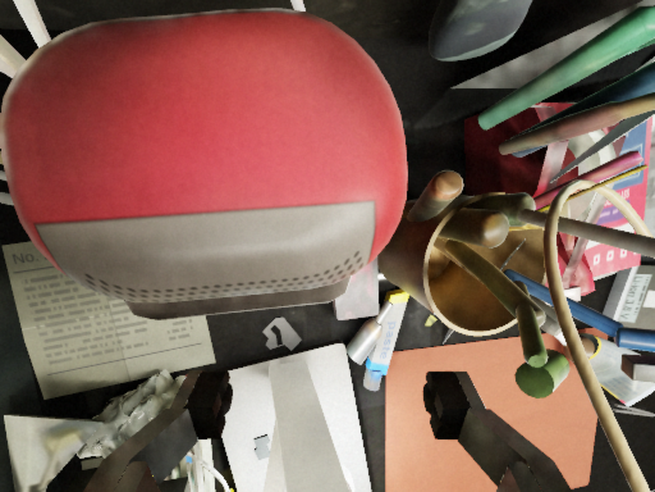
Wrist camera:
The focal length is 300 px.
Input: Of the two, the point at (146, 479) and the point at (411, 378), which is closest to the camera?
Output: the point at (146, 479)
Input: What depth would a depth sensor at the camera report for the red loudspeaker at pixel (137, 119), in centimeters? No need to be exact. Say it as you would aloud.
Output: eight centimetres
Input: What's the camera depth reading for the point at (564, 22), in centimeters? No need to be exact. Say it as you would aloud.
Output: twenty-five centimetres
Input: From the red loudspeaker at pixel (137, 119), how far is the point at (241, 369), in centimeters? No need to be exact. Say it as you would aloud.
Output: twenty-four centimetres
Input: How far apart are the point at (411, 378) and the point at (45, 345) in real space, point to point, in centimeters? No need to be exact. Say it as you would aloud.
Output: thirty-two centimetres
Input: Can you tell if the point at (470, 286) is more than 10 centimetres away from the camera?
Output: yes
Input: Guess how far the point at (45, 345) is from the lens. (in centimeters) No need to be exact. Say it as you would aloud.
Output: twenty-four centimetres
Input: how far away is the point at (146, 479) from the point at (564, 22)
(in centimeters) No need to be exact. Say it as you would aloud.
Output: thirty-nine centimetres
